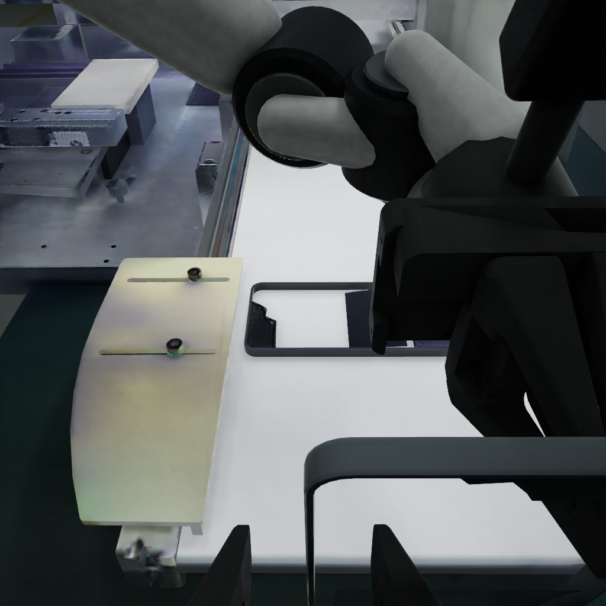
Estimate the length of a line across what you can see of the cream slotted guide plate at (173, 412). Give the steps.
Actual size ≈ 9.7 cm
Opposite edges: (76, 378), (223, 399)
Size in the image = √((223 - 76)² + (399 - 378)²) = 148 px
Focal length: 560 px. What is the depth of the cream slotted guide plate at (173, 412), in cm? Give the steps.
Depth = focal length · actual size / size in the image = 560 · 9.7 / 148 = 36.7 cm
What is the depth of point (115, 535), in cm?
40.0
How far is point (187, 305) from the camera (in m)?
0.413
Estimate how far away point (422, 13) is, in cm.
75.3
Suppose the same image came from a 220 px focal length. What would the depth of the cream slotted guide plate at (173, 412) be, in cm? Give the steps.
Depth = focal length · actual size / size in the image = 220 · 9.7 / 148 = 14.4 cm
